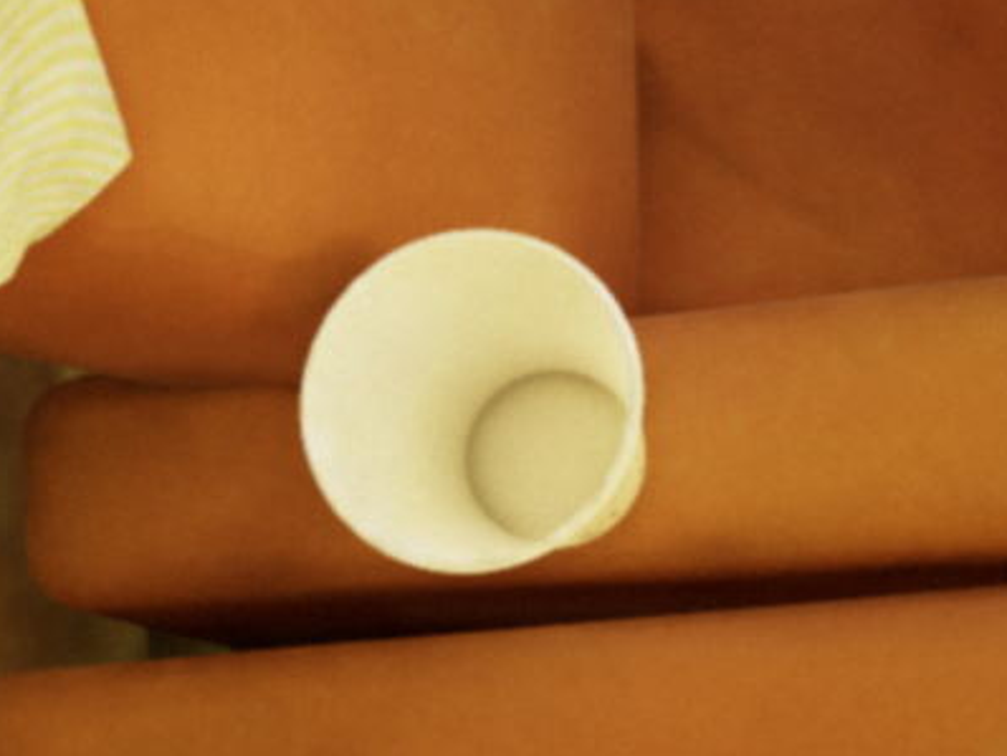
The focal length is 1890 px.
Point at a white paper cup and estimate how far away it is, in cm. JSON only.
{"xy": [537, 408], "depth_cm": 58.3}
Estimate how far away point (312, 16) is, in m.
0.506
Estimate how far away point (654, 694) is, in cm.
55.9
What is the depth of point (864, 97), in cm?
75.7
